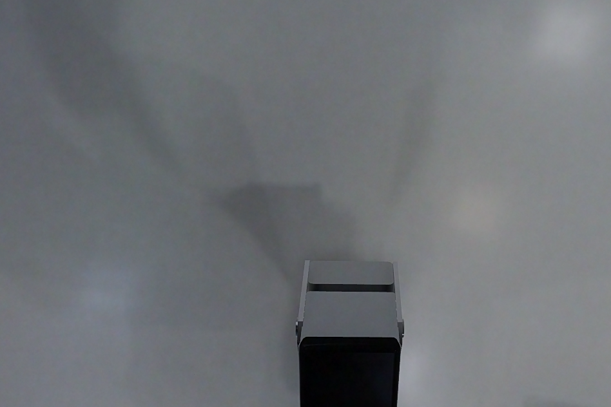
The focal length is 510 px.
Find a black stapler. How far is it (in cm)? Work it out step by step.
Pixel: (341, 346)
Edge pixels: (299, 387), (398, 387)
Apparent span = 398 - 299 = 99 px
Actual span ≈ 1.3 cm
Depth = focal length * actual span / apparent span = 510 * 1.3 / 99 = 6.7 cm
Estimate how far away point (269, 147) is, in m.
0.106
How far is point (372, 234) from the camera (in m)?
0.115
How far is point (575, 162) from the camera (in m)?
0.111
